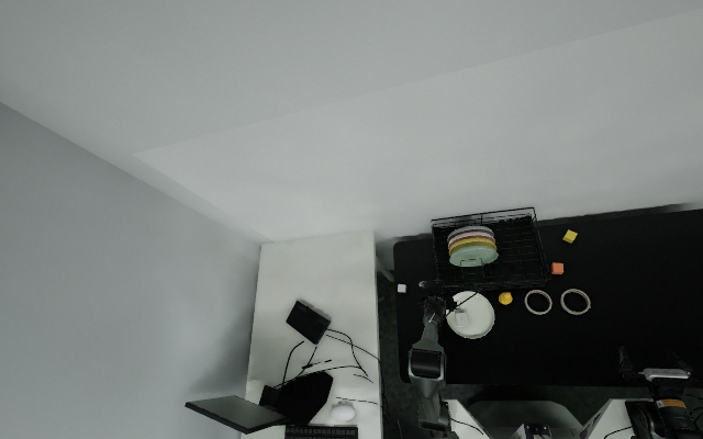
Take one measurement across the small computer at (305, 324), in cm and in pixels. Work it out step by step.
True size ≈ 11.3 cm
Edges: (300, 333), (314, 310)
Size in the image = √((314 − 300)² + (333 − 310)²) = 27 px
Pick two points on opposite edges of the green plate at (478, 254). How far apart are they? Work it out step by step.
True size ≈ 18.3 cm
Edges: (450, 256), (497, 256)
Size in the image = 497 − 450 = 47 px
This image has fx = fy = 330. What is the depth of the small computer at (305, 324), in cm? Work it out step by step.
Distance from the camera = focal length × true size ÷ size in the image = 330 × 11.3 ÷ 27 = 138.1 cm
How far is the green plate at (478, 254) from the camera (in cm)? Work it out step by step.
Distance from the camera = focal length × true size ÷ size in the image = 330 × 18.3 ÷ 47 = 128.5 cm
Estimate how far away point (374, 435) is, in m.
1.20
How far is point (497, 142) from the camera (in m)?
0.94
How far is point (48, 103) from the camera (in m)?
0.78
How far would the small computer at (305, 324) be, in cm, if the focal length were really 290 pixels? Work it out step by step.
Distance from the camera = focal length × true size ÷ size in the image = 290 × 11.3 ÷ 27 = 121.4 cm
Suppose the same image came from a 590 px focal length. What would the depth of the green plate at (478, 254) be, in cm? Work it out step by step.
Distance from the camera = focal length × true size ÷ size in the image = 590 × 18.3 ÷ 47 = 229.7 cm
